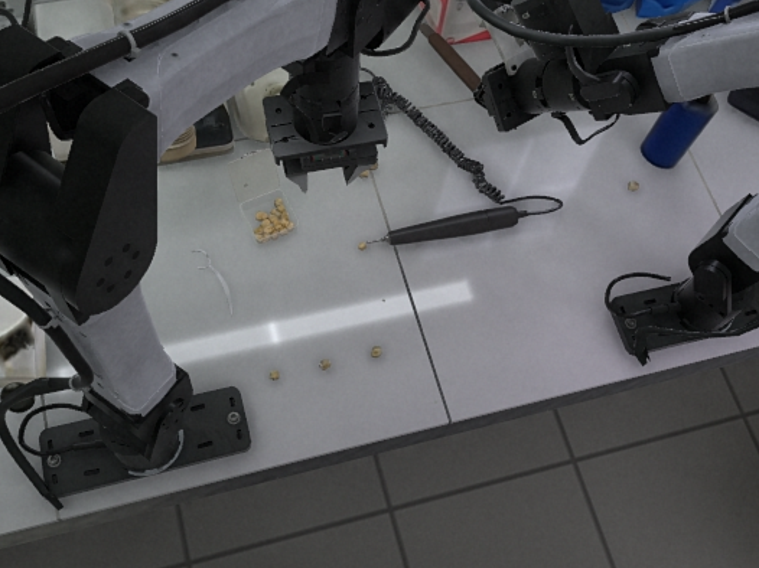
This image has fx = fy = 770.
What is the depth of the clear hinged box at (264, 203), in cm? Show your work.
True size ~ 10.0 cm
Edges: (245, 154), (278, 240)
Size in the image = sqrt((278 - 245)**2 + (240 - 154)**2) = 92 px
Distance = focal length * true size / size in the image = 770 * 10.0 / 92 = 83.7 cm
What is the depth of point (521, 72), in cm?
80.3
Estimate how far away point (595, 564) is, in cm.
153.0
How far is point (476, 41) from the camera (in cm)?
100.9
